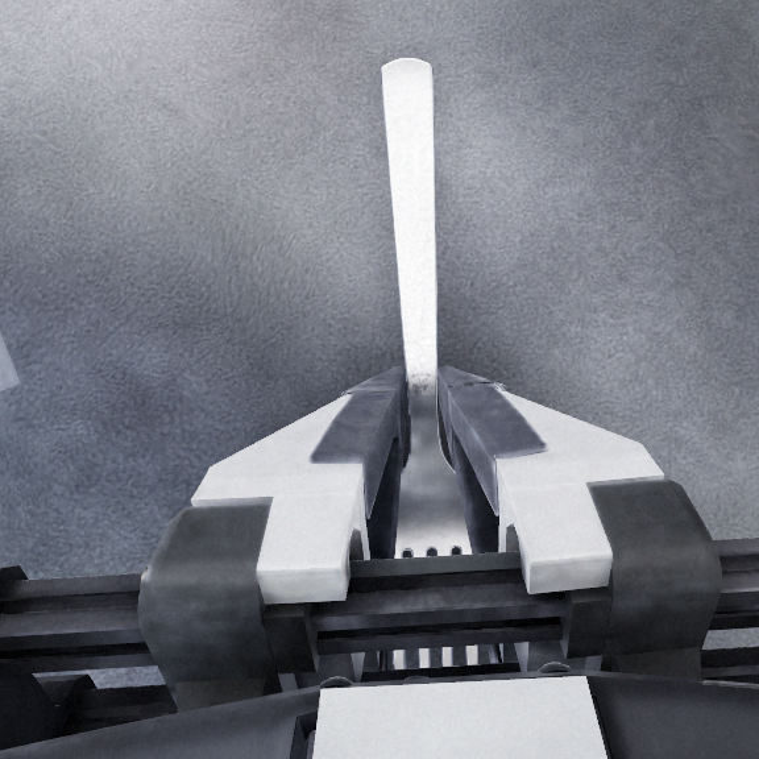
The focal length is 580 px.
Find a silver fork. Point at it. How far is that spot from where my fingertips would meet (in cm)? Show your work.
Where the fingertips would meet: pixel (422, 375), depth ≈ 16.4 cm
Silver fork: pixel (414, 202), depth ≈ 17.2 cm
Ahead = object depth − fingertip depth = 17.2 − 16.4 = 0.8 cm
Right of the fingertips ≈ -0.3 cm
Down from the fingertips ≈ -5.1 cm
Total distance = √(ahead² + right² + down²) = √(0.8² + (-0.3)² + (-5.1)²) = 5.2 cm
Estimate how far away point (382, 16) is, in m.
0.206
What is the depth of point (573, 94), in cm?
20.4
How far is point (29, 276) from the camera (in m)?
0.193
